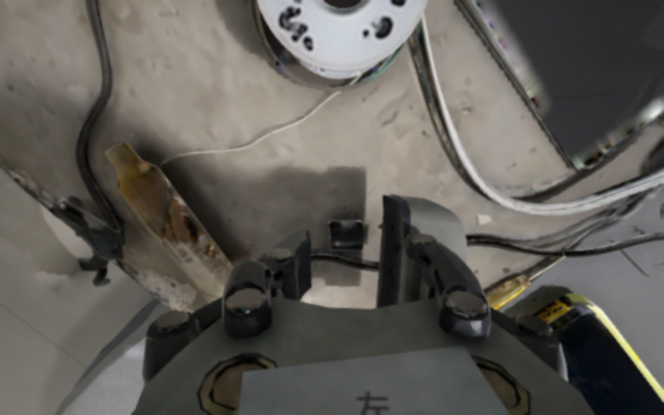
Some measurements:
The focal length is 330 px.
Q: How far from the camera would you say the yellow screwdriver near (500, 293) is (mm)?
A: 166 mm
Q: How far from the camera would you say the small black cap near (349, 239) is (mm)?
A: 150 mm
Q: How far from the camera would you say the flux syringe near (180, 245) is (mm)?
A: 143 mm
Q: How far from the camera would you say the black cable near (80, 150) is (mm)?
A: 148 mm
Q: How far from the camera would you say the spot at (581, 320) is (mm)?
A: 150 mm
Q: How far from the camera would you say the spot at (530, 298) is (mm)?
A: 172 mm
